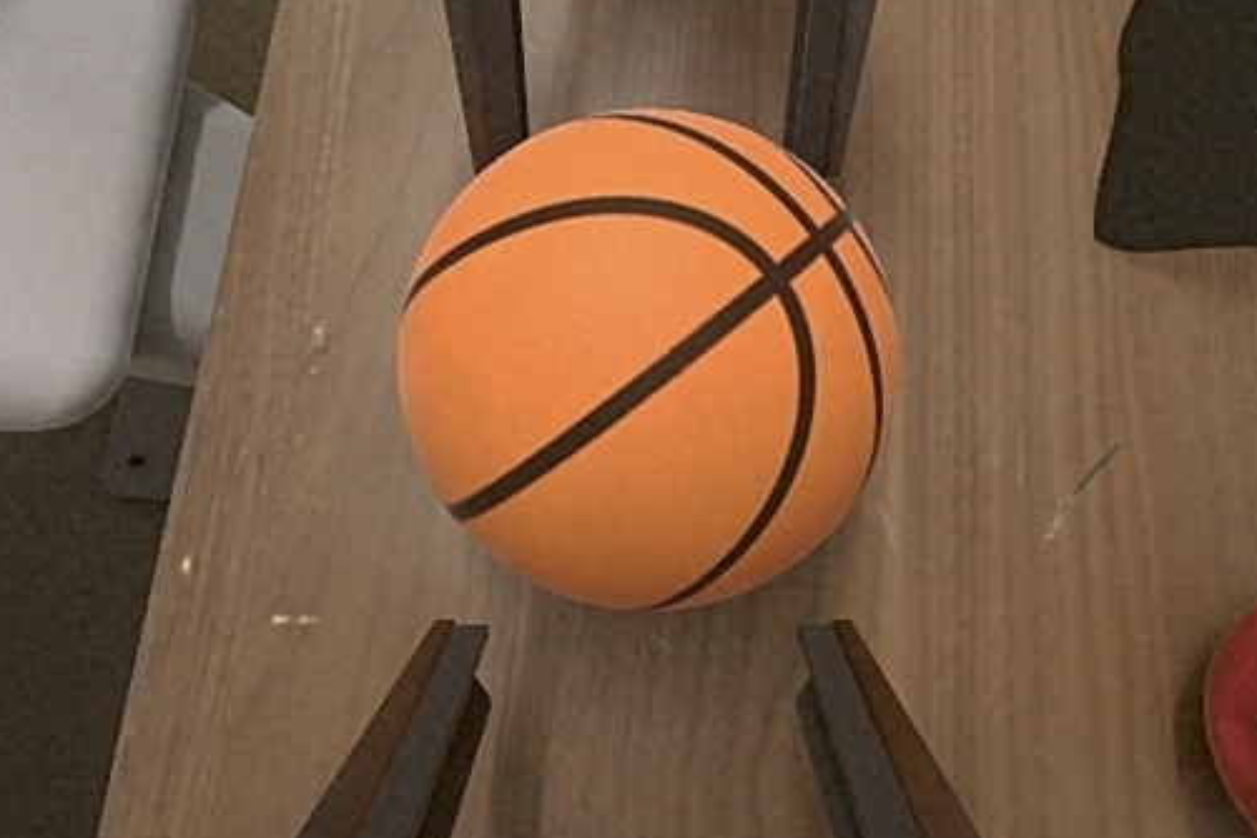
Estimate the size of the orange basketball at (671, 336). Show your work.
True size ≈ 10.1 cm
Endpoints: (472, 536), (825, 183)
Size in the image = sqrt((825 - 472)^2 + (536 - 183)^2) = 499 px
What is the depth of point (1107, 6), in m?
0.292
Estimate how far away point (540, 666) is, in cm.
24.3
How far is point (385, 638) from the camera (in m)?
0.245
